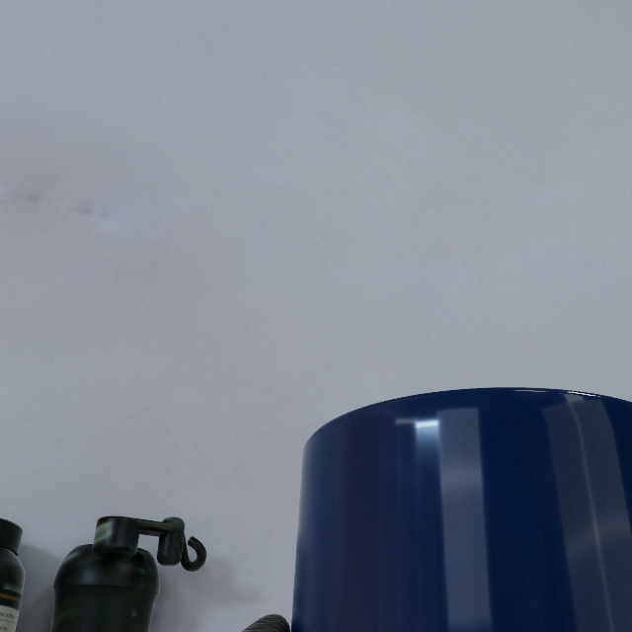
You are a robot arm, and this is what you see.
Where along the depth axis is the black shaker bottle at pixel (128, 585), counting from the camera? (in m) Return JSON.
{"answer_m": 0.609}
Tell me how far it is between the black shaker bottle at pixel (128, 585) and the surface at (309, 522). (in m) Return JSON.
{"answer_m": 0.537}
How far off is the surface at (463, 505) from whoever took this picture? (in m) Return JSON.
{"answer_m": 0.112}
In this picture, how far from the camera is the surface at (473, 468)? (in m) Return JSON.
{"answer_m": 0.114}
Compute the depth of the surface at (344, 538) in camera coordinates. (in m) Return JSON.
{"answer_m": 0.122}
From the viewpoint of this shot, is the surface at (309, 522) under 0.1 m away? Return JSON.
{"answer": false}
